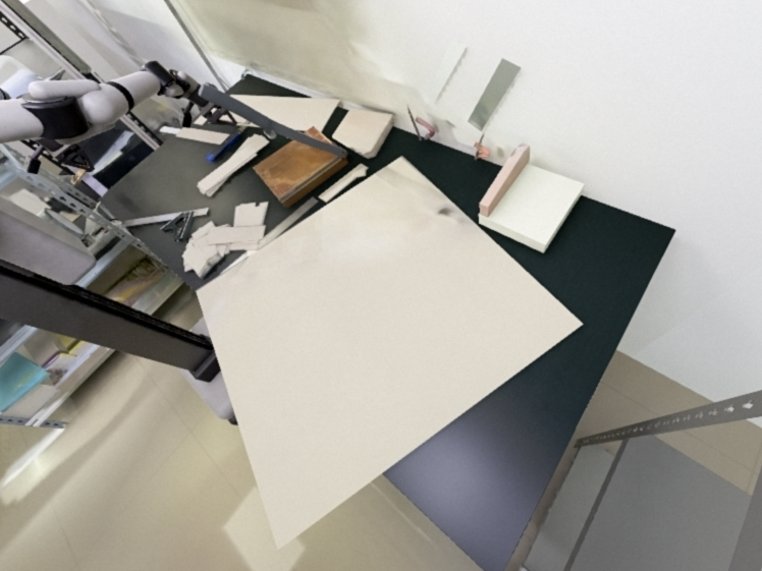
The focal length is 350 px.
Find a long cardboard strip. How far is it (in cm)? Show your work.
Position in the image: (218, 173)
Edges: (201, 187), (265, 138)
Size in pixels = √((265 − 201)² + (187 − 138)²) = 81 px
Physical size ≈ 25.2 cm
Depth = focal length × physical size ÷ size in pixels = 350 × 25.2 ÷ 81 = 108.9 cm
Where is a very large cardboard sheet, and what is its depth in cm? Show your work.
Position in the image: (439, 328)
Edges: (237, 420), (486, 235)
Size in pixels = √((486 − 237)² + (420 − 235)²) = 310 px
Physical size ≈ 66.9 cm
Depth = focal length × physical size ÷ size in pixels = 350 × 66.9 ÷ 310 = 75.5 cm
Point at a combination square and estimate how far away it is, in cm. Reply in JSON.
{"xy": [179, 233], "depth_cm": 101.0}
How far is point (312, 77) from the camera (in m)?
1.204
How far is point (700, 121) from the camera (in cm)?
56.9
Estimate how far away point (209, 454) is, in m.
1.519
